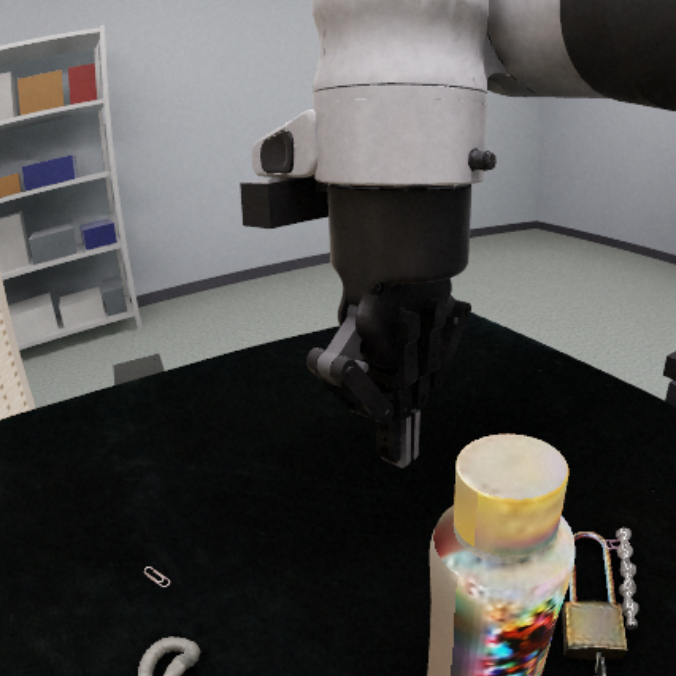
Of the two, the spot at (19, 627) and the padlock at pixel (587, 629), which is closest to the camera? Tell me briefly.
Pretty sure it's the padlock at pixel (587, 629).
Give the 3D distance separating the spot at (370, 664) and the padlock at pixel (587, 629). Tell me briefly.
Straight line: 13 cm.
In three-dimensional space, how far apart are the spot at (387, 207) and the spot at (351, 638)? Tell me briefly.
Estimated: 24 cm.
Can you estimate how far the spot at (19, 627) is from the spot at (343, 80)? Tell me briefly.
It's about 39 cm.
Report the depth value at the spot at (351, 638). Tell me briefly.
28 cm or so.
which of the spot at (370, 664) and the spot at (265, 603) does the camera see from farther away
Tell me briefly.
The spot at (265, 603) is more distant.
Determine whether the spot at (343, 80) is located at a distance greater than 10 cm from the camera.
yes
distance from camera to the spot at (310, 400)? Tell me briefly.
Roughly 56 cm from the viewpoint.
